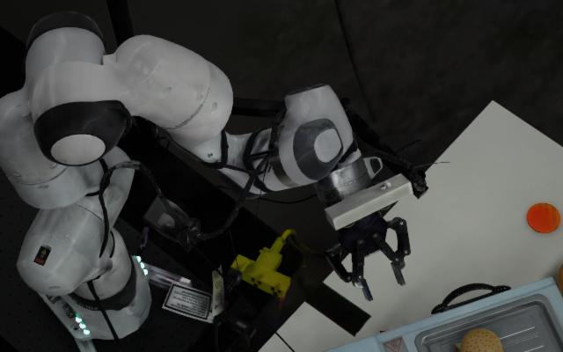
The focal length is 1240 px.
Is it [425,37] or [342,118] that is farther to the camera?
[425,37]

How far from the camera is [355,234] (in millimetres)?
1960

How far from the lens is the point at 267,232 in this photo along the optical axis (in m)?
2.296

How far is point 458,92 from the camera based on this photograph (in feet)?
10.955

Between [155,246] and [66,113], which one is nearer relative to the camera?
[66,113]

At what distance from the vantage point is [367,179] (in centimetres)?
193.4

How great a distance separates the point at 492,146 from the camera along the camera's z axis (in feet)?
7.791

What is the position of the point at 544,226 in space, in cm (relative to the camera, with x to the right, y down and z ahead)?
(48.2, 9.3, 228.1)

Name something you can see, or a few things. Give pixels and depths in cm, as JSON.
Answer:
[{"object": "light blue appliance", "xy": [377, 341], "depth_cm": 198.1}, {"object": "flat orange disc", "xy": [539, 214], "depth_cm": 229.4}]

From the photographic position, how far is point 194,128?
65.67 inches

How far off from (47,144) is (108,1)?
471 mm

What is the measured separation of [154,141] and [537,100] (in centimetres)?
132.0

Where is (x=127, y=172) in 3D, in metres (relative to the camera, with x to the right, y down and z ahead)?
(-0.238, -0.006, 1.912)

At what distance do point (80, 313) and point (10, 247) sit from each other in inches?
10.66

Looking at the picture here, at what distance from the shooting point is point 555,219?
2.287 meters

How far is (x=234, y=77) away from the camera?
3.400m

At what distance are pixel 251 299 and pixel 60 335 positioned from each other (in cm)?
34.5

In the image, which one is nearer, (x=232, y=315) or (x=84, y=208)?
(x=84, y=208)
